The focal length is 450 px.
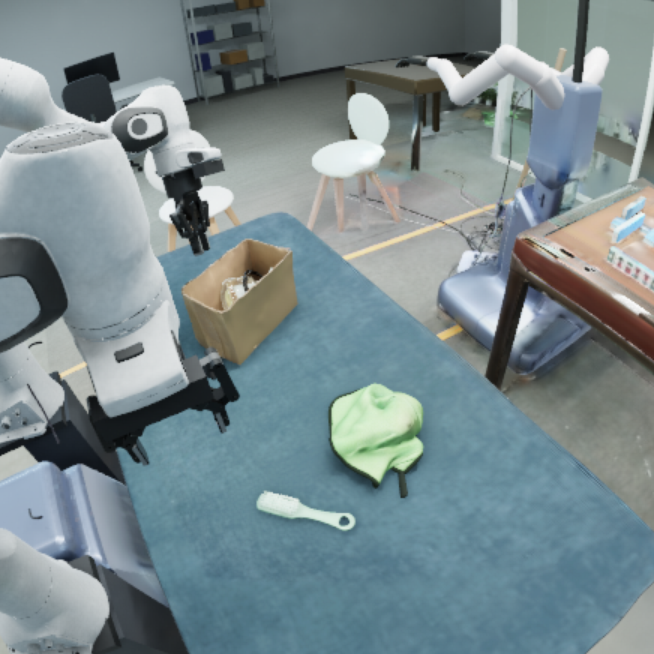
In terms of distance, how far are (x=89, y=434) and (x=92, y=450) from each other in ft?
0.153

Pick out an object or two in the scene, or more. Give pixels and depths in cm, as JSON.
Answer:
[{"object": "light green brush", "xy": [293, 509], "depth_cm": 67.9}, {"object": "brown cardboard box", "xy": [242, 332], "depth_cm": 92.0}, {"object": "green cloth", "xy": [378, 423], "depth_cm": 72.9}]

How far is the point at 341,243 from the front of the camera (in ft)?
8.765

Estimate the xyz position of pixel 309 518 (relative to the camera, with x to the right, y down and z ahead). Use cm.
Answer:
(-2.8, 30.8, 67.7)

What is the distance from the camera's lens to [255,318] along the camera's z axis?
949 millimetres

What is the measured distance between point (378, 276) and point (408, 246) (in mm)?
351

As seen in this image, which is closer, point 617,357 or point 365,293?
point 365,293

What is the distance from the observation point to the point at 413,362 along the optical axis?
0.917 metres

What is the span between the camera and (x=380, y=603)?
566 mm

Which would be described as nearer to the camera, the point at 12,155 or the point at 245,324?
the point at 12,155

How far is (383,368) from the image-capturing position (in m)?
0.912

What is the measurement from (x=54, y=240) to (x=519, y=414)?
2.629 ft

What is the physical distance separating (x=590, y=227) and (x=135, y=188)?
144.8 centimetres

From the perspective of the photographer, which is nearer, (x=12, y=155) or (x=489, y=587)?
(x=12, y=155)

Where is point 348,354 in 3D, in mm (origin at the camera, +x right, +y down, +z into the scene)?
(46, 59, 948)

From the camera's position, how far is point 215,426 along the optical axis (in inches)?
32.78

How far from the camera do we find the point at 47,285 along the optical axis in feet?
0.777

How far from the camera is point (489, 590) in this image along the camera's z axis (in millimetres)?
559
